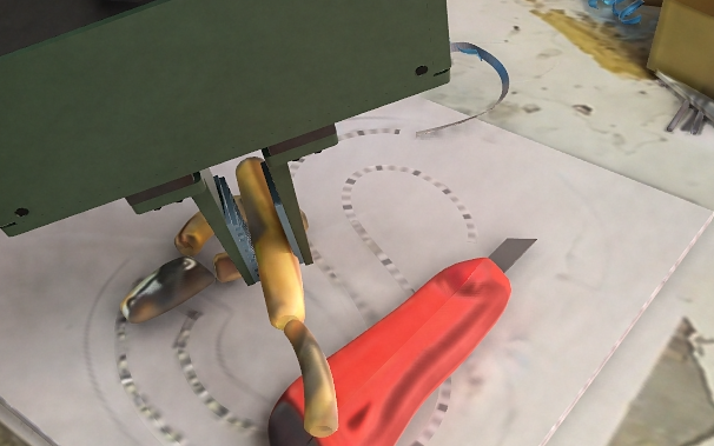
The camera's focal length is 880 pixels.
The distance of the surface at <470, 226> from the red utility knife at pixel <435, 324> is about 9.4 centimetres.
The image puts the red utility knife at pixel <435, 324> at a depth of 41.1 centimetres.
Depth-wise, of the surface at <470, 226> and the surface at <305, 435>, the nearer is the surface at <305, 435>.
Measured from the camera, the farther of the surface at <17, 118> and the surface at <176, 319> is the surface at <176, 319>.
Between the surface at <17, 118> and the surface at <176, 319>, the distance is 20.8 centimetres.
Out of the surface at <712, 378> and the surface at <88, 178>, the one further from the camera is the surface at <712, 378>.
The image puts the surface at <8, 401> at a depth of 39.0 centimetres.
